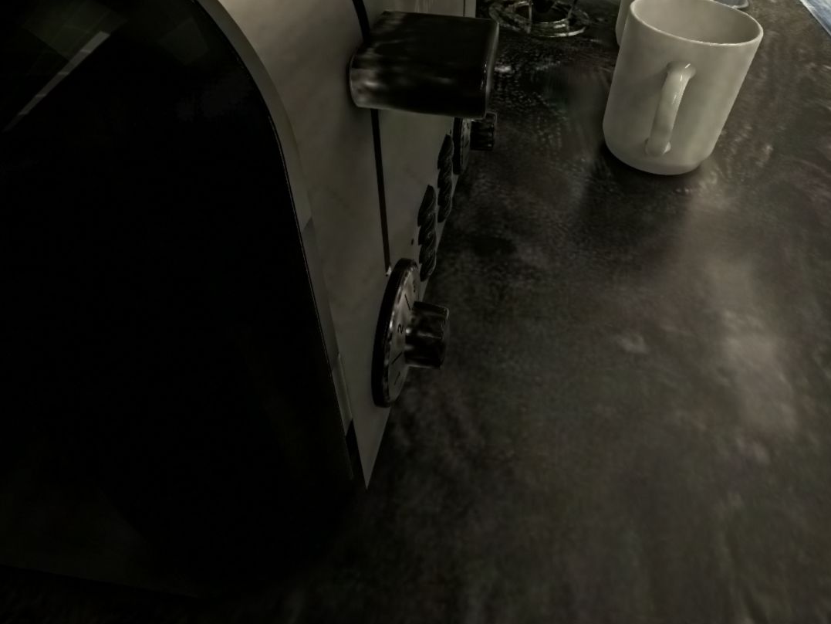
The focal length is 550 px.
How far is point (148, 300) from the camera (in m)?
0.088
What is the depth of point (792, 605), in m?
0.185
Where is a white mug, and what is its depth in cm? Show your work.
Position in the image: (679, 59)
Opposite edges: (614, 69), (735, 100)
Size in pixels = √((735 - 614)² + (100 - 69)²) = 125 px
Physical size ≈ 7.4 cm
Depth = focal length · physical size / size in pixels = 550 · 7.4 / 125 = 32.6 cm
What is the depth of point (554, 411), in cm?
23.1
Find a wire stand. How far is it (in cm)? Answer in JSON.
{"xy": [505, 6], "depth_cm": 56.0}
